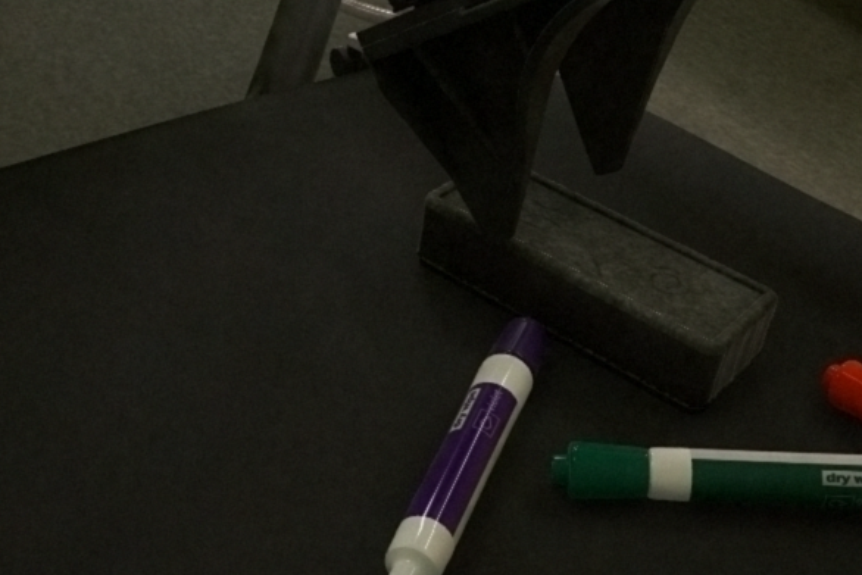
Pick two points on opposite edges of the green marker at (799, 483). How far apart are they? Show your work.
Actual span ≈ 1.6 cm
Endpoints: (799, 505), (800, 453)
Span in pixels = √((800 - 799)² + (505 - 453)²) = 52 px
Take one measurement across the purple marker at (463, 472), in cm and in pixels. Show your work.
Actual span ≈ 1.7 cm
Endpoints: (435, 458), (485, 483)
Span in pixels = √((485 - 435)² + (483 - 458)²) = 56 px
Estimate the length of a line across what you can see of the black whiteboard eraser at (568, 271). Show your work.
Actual span ≈ 13.0 cm
Endpoints: (425, 201), (752, 363)
Span in pixels = √((752 - 425)² + (363 - 201)²) = 365 px
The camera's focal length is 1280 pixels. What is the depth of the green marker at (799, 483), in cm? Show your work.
Distance from the camera = focal length × actual span / span in pixels = 1280 × 1.6 / 52 = 39.4 cm
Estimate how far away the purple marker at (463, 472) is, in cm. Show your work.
Distance from the camera = focal length × actual span / span in pixels = 1280 × 1.7 / 56 = 38.9 cm
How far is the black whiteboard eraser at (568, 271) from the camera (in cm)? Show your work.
Distance from the camera = focal length × actual span / span in pixels = 1280 × 13.0 / 365 = 45.6 cm
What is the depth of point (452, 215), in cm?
46.5
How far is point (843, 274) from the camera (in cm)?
53.5
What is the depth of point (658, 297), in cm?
43.8
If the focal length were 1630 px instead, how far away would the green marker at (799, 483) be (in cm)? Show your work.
Distance from the camera = focal length × actual span / span in pixels = 1630 × 1.6 / 52 = 50.2 cm
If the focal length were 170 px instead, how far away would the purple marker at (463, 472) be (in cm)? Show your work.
Distance from the camera = focal length × actual span / span in pixels = 170 × 1.7 / 56 = 5.2 cm
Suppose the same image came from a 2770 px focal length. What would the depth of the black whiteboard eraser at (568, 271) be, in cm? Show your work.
Distance from the camera = focal length × actual span / span in pixels = 2770 × 13.0 / 365 = 98.7 cm
